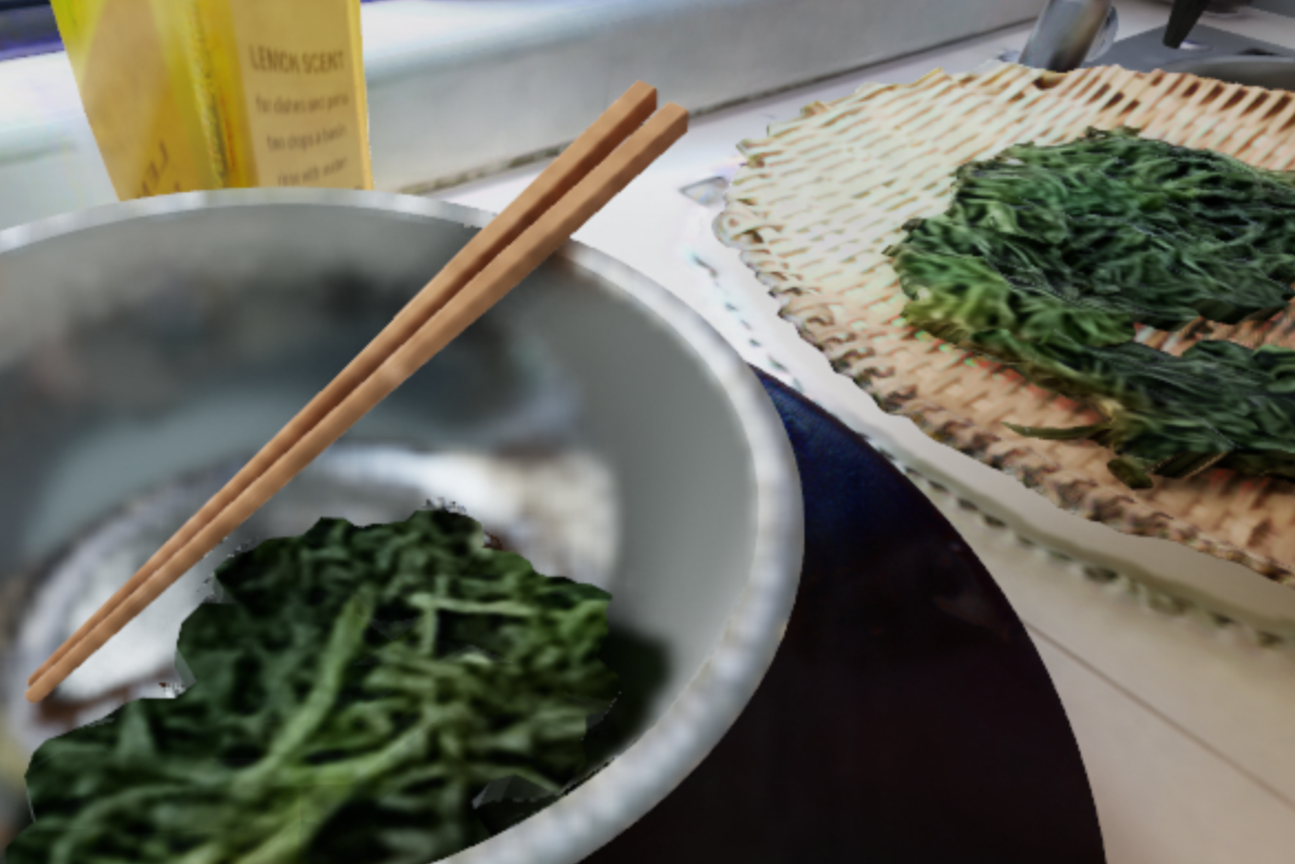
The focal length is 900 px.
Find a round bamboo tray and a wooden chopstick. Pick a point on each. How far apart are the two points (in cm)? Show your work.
Round bamboo tray: at (792, 237), depth: about 45.6 cm
Wooden chopstick: at (412, 361), depth: about 22.4 cm
Difference across the image: about 20.0 cm
Depth difference = 45.6 - 22.4 = 23.2 cm
Distance = sqrt(difference across the image^2 + depth difference^2) = sqrt(20.0^2 + 23.2^2) = 30.6 cm
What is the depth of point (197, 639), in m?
0.207
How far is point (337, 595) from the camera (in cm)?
22.1
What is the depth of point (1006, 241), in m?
0.466
